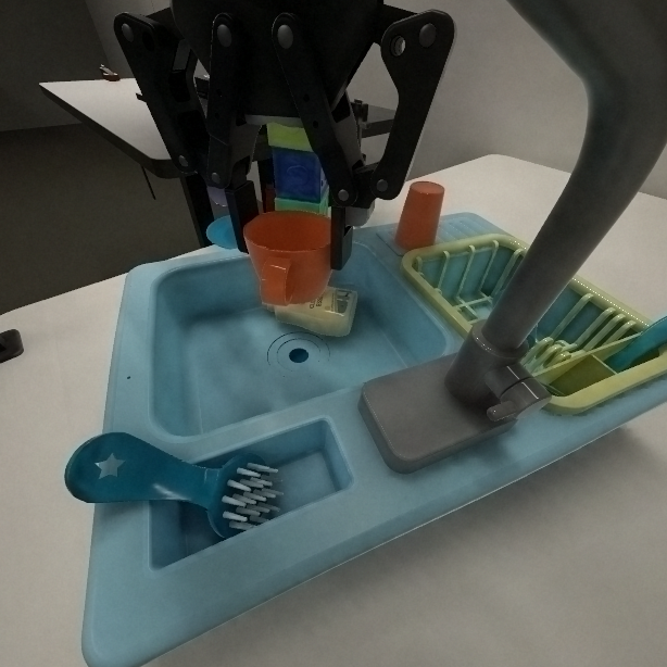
the orange container @ (291,237) depth (from camera) ... 20.8 centimetres
the orange cup @ (407,234) ↔ pixel (641,390) distance ... 20.5 centimetres
Euclidean distance the blue toy brush @ (228,505) to the orange container @ (291,237) ... 16.6 centimetres
